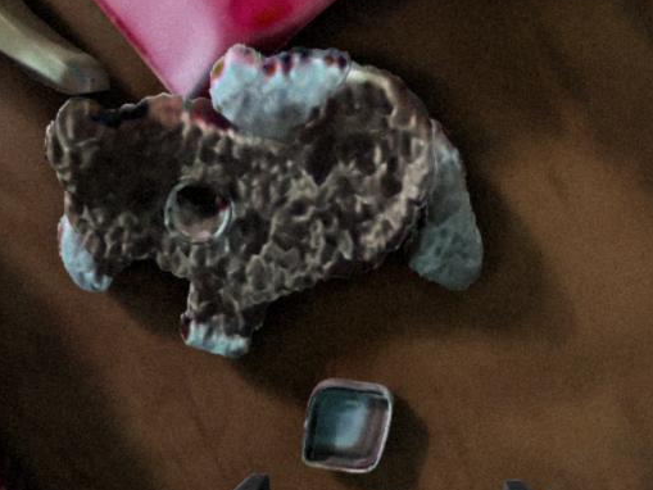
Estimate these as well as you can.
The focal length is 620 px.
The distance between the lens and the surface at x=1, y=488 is 138 mm.
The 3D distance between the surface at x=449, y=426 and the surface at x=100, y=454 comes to 75 mm.
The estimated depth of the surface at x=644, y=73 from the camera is 104 mm.
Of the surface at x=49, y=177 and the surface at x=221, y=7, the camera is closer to the surface at x=221, y=7.
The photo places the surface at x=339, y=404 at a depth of 129 mm.
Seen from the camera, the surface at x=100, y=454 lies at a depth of 141 mm.
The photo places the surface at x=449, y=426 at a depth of 130 mm.
